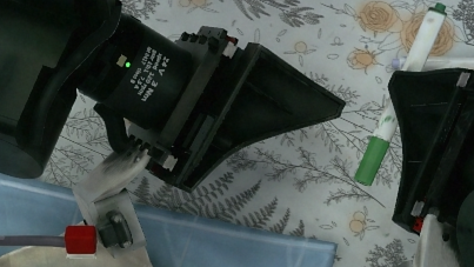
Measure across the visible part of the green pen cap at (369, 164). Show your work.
Real size ≈ 3.2 cm
Opposite edges: (361, 184), (381, 138)
Apparent size = √((381 − 361)² + (184 − 138)²) = 50 px
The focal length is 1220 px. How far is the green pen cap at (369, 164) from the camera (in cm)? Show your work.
Depth = focal length × real size ÷ apparent size = 1220 × 3.2 ÷ 50 = 78.1 cm
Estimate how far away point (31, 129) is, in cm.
69.5
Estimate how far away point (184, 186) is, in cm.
74.5
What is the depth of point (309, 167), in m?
0.903
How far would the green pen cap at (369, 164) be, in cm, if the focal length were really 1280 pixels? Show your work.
Depth = focal length × real size ÷ apparent size = 1280 × 3.2 ÷ 50 = 81.9 cm
